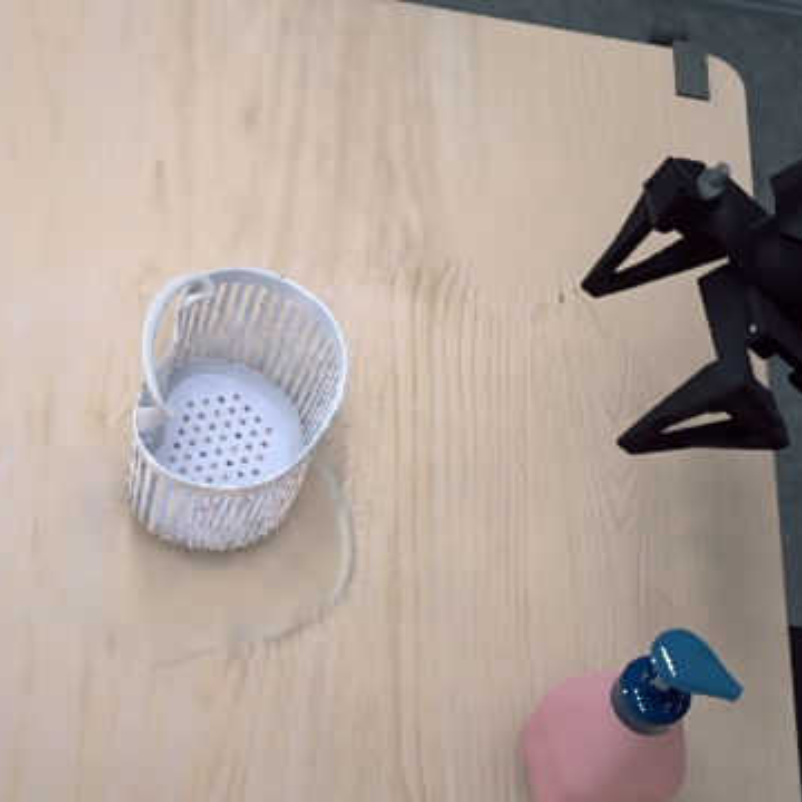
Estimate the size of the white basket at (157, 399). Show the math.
True span ≈ 15.5 cm
Edge pixels: (224, 550), (253, 267)
Span in pixels = √((253 - 224)² + (550 - 267)²) = 284 px
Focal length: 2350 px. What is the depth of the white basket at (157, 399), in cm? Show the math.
Depth = focal length × true span / span in pixels = 2350 × 15.5 / 284 = 128.3 cm
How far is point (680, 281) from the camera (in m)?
1.455
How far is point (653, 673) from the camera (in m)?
1.155
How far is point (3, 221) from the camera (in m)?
1.373
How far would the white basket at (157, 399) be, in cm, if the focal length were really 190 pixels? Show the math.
Depth = focal length × true span / span in pixels = 190 × 15.5 / 284 = 10.4 cm
